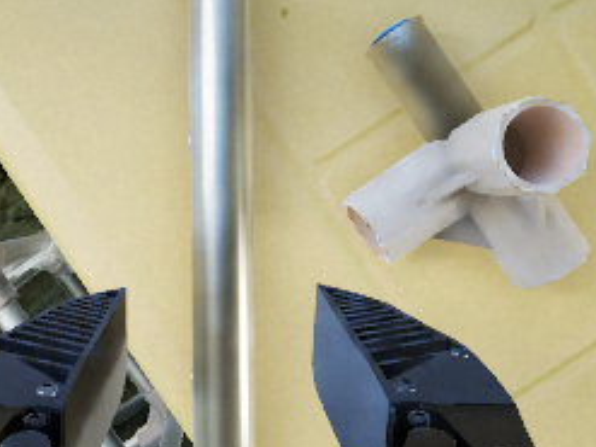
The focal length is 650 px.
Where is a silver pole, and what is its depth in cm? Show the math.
Location: (213, 155)
Edges: (190, 238), (252, 237)
Span in pixels = sqrt((252 - 190)**2 + (238 - 237)**2) = 62 px
Actual span ~ 2.1 cm
Distance from the camera = focal length * actual span / span in pixels = 650 * 2.1 / 62 = 22.0 cm
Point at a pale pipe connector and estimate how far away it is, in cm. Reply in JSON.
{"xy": [488, 182], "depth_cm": 18.9}
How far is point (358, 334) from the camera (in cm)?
14.0
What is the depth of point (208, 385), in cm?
21.7
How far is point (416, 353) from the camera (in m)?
0.14
